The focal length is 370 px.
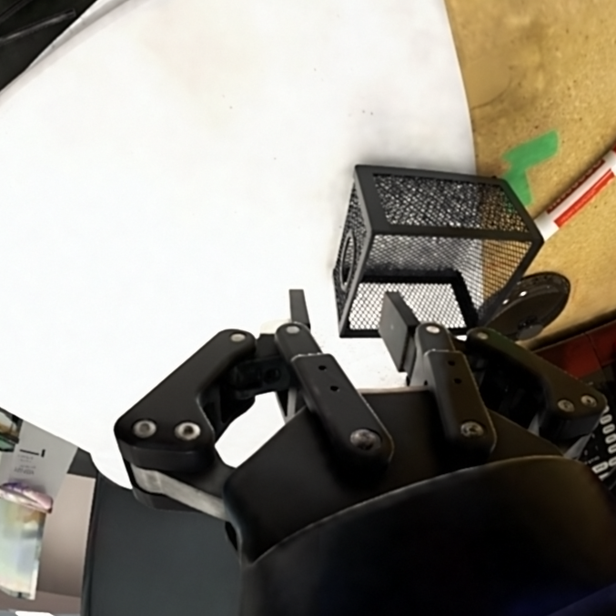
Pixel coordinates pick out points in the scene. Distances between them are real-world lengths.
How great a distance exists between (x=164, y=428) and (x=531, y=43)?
24.4 centimetres

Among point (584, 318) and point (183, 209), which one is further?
point (584, 318)

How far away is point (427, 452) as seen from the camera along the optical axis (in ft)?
0.259

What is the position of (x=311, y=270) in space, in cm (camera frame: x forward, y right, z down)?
(29.1, 0.3, -2.9)

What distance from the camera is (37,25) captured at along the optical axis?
51.6 cm

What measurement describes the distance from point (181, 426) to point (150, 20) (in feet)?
0.586

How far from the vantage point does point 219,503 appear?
72 mm

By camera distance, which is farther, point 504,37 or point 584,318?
point 584,318

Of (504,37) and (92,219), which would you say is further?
(92,219)

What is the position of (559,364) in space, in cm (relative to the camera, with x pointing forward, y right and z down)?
(39.7, 31.9, 8.3)

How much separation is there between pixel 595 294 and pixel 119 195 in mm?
507

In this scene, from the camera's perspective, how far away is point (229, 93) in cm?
16.8

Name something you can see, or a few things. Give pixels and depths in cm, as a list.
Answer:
- red white marker (602, 166): 20.1 cm
- black mesh box (365, 175): 20.2 cm

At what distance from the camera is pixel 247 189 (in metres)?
0.223

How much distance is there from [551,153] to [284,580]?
277mm

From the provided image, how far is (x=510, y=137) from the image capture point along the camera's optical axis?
0.646ft

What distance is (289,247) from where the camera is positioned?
10.57 inches

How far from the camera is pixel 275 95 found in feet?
0.563
